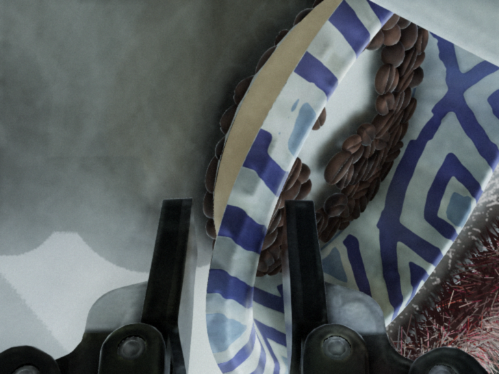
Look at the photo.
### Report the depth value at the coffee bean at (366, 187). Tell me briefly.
The depth of the coffee bean at (366, 187) is 8.8 in.

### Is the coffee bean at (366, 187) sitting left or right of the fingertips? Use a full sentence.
Relative to my fingers, the coffee bean at (366, 187) is on my right.

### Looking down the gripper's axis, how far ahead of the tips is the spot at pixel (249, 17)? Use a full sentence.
Measured along the approach axis, the fingertips are short of the spot at pixel (249, 17) by 1.1 in.

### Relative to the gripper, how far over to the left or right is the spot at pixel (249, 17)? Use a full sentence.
For the fingers to line up with the spot at pixel (249, 17), the hand should shift 0.1 in right.

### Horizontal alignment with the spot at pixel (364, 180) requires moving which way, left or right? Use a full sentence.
Compared with the jaws, the spot at pixel (364, 180) is off to the right.

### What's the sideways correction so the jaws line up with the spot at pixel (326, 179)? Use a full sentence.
Seen from the wrist camera, the spot at pixel (326, 179) is offset from the fingertips by 1.1 in right.

